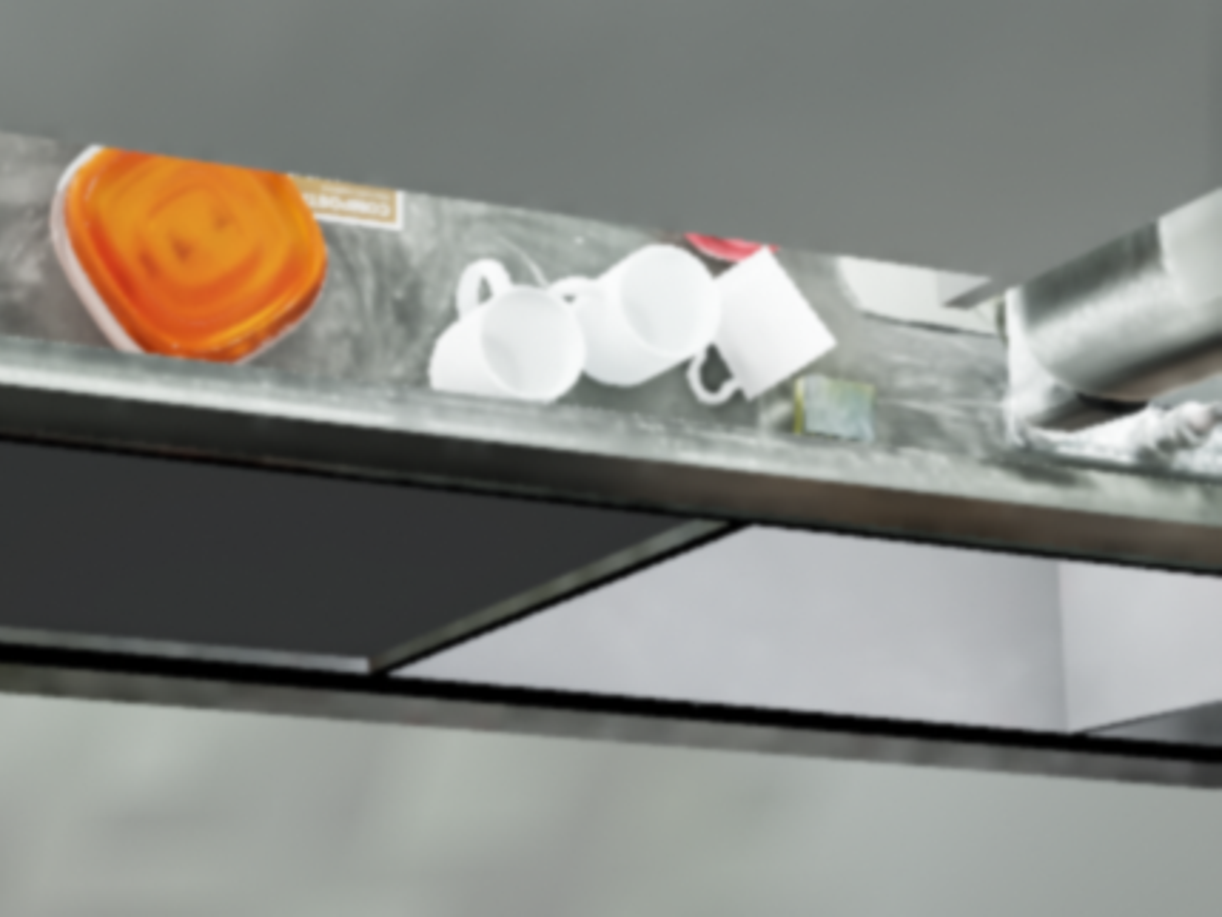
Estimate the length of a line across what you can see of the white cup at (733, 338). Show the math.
Physical size: about 9.1 cm
Endpoints: (689, 368), (799, 295)
Size in pixels = sqrt((799 - 689)^2 + (368 - 295)^2) = 132 px
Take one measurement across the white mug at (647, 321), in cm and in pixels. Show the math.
Physical size: about 7.9 cm
Endpoints: (621, 263), (668, 369)
Size in pixels = sqrt((668 - 621)^2 + (369 - 263)^2) = 116 px
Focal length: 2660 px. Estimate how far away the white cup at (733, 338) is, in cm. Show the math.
Depth = focal length * physical size / size in pixels = 2660 * 9.1 / 132 = 183.4 cm
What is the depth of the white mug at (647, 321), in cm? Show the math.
Depth = focal length * physical size / size in pixels = 2660 * 7.9 / 116 = 181.2 cm
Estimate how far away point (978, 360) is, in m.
1.96
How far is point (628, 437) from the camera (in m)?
1.73
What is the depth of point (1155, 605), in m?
2.70
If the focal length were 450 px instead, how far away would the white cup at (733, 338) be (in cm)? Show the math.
Depth = focal length * physical size / size in pixels = 450 * 9.1 / 132 = 31.0 cm
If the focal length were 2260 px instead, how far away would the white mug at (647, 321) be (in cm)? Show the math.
Depth = focal length * physical size / size in pixels = 2260 * 7.9 / 116 = 153.9 cm
